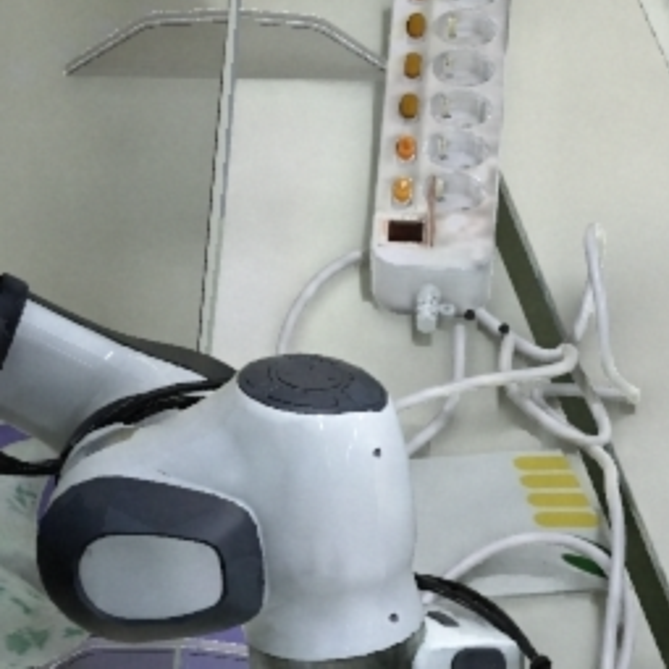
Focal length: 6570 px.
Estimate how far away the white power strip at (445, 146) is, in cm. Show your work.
Real size ≈ 7.3 cm
Edges: (380, 142), (500, 151)
Size in pixels = √((500 - 380)² + (151 - 142)²) = 120 px
Depth = focal length × real size / size in pixels = 6570 × 7.3 / 120 = 399.7 cm
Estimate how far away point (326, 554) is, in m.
3.117
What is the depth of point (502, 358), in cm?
384.5
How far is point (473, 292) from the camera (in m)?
3.886
